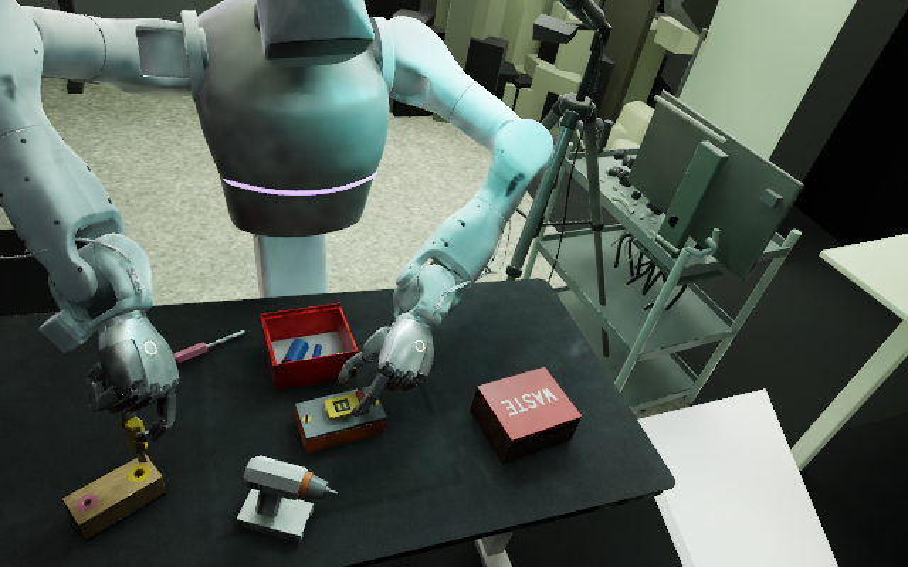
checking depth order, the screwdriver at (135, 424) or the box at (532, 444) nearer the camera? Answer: screwdriver
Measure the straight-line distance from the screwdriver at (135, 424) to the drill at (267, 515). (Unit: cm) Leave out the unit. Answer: 23.0
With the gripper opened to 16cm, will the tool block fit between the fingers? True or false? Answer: True.
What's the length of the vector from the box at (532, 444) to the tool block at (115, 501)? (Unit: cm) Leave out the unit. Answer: 65.2
